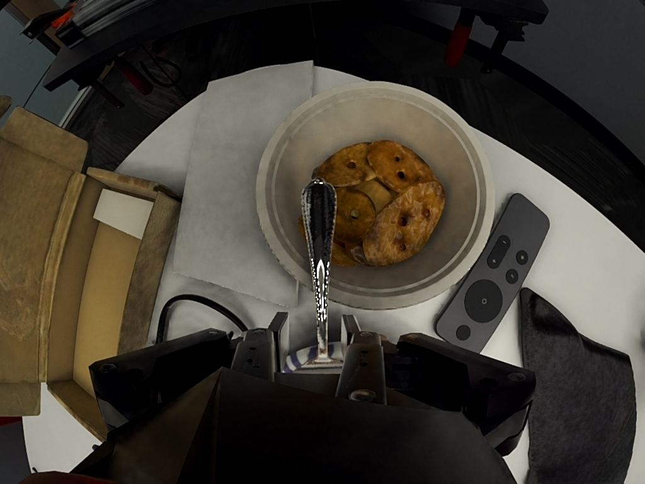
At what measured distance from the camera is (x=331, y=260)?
0.651 ft

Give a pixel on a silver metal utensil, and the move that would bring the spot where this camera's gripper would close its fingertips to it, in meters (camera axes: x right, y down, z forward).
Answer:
[315,218], offset (0.001, -0.061, -0.010)

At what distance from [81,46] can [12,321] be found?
0.324 meters

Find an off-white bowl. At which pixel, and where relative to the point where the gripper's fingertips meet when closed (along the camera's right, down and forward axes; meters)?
(278, 172), offset (-0.025, -0.095, 0.029)

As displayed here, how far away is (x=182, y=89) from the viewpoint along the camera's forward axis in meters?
1.229

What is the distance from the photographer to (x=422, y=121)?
18.9 centimetres

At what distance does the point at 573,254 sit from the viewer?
19.7cm

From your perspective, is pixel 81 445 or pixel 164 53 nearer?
pixel 81 445

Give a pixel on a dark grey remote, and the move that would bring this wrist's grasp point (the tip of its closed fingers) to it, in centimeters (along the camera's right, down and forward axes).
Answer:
(518, 254), offset (16.1, -3.9, 3.8)

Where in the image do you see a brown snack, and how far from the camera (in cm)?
(385, 244), 20.2 cm

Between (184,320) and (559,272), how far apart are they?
1.108 feet

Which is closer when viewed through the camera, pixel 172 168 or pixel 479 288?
pixel 479 288

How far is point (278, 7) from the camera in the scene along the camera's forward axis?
0.272m

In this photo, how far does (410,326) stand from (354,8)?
5.037ft

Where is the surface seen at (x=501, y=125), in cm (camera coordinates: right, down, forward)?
(76.4, -49.8, 100.4)

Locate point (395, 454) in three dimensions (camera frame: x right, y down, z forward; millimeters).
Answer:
(6, 17, 19)

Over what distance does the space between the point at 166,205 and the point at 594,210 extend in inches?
16.04

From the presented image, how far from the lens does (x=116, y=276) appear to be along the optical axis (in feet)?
0.812

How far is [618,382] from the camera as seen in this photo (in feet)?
0.497

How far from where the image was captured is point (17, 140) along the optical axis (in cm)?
15.1

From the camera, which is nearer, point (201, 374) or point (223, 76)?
point (201, 374)
